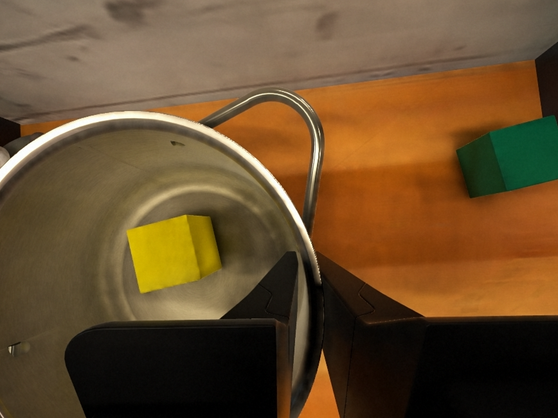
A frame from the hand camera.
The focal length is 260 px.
(1) From this vantage point, how far off is the green cube at (492, 157)?
Solution: 12.4 cm
(2) How far does the camera sit from the yellow block at (197, 253)?
Solution: 11.5 cm
(3) Is pixel (270, 33) nearer to the point the photo was taken from than pixel (535, 94)?
Solution: yes
(4) How far off is pixel (481, 307) from whoever took this picture?
Solution: 14.4 cm
(5) Between the green cube at (492, 157) and the yellow block at (197, 253), how far is it?
Solution: 14.5 cm
(6) Checking: how far is pixel (256, 134) from pixel (535, 94)?
Solution: 16.2 cm
